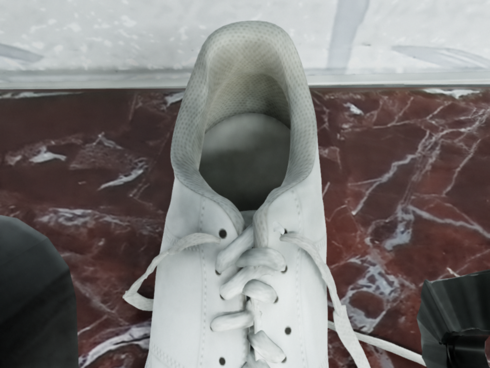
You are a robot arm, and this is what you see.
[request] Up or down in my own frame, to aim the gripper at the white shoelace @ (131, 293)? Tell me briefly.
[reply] You'd move down.
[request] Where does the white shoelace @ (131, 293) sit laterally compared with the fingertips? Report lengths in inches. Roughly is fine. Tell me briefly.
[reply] Should be 2 in left.
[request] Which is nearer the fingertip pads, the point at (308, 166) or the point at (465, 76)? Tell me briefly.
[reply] the point at (308, 166)
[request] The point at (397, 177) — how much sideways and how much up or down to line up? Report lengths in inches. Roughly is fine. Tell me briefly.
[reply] That's 5 in right and 0 in up.
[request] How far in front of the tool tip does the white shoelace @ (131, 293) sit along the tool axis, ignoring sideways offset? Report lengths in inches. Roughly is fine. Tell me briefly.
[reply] Estimated 7 in.
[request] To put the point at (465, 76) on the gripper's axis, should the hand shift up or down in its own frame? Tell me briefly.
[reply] Go up.
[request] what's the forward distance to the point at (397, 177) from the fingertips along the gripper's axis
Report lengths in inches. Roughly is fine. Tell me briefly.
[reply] It's 10 in.
